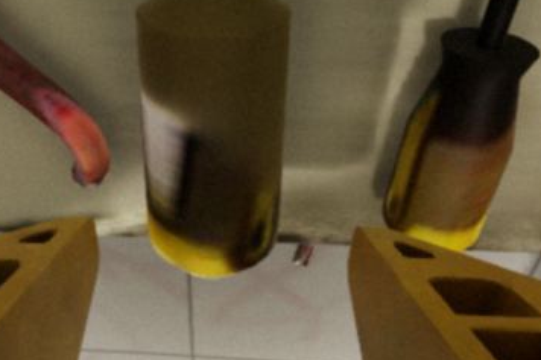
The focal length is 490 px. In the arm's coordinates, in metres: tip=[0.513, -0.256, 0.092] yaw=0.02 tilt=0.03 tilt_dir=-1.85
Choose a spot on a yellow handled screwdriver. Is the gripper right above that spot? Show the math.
Yellow handled screwdriver: pixel (459, 183)
Going straight down, the gripper lands at: (222, 175)
Offset right in the picture ≈ 0.061 m
Offset up in the picture ≈ -0.008 m
Picture right, in the arm's axes = (cos(yaw), sin(yaw)) = (cos(0.02), sin(0.02)) = (1.000, 0.020)
Picture up, in the arm's axes = (-sin(yaw), cos(yaw)) = (-0.020, 1.000)
Move = offset right × picture right + offset up × picture up = 0.061 × (1.000, 0.020) + (-0.008) × (-0.020, 1.000) = (0.061, -0.007) m
Goal = tip + move = (0.513, -0.256) + (0.061, -0.007) = (0.574, -0.263) m
Length of the move = √(0.061² + (-0.007)²) = 0.061 m
Lined up (within 0.02 m)? 0.061 ≥ 0.02, so no
